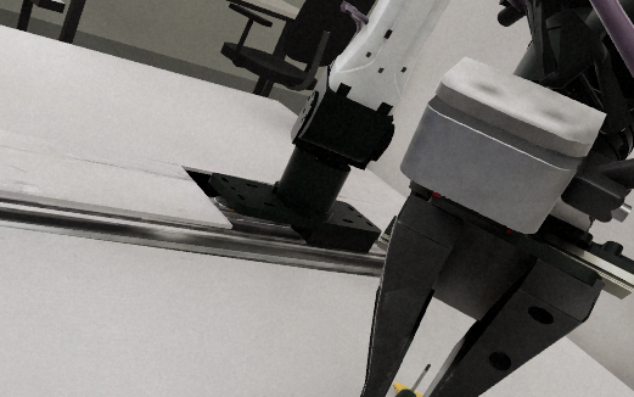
In this image, the depth of the point at 553,6 is roughly thirteen inches.
Of the point at 209,281 and the point at 484,362, the one in front from the camera's view is the point at 484,362.
Between the point at 97,326 and the point at 220,171, the one that lies farther from the camera is the point at 220,171.
From the viewpoint of this photo, the point at 405,121 is forty-one inches away.
The camera depth at the point at 388,175 is forty-two inches.
Measured point to point, the point at 209,281 and the point at 484,362 are twelve inches apart.
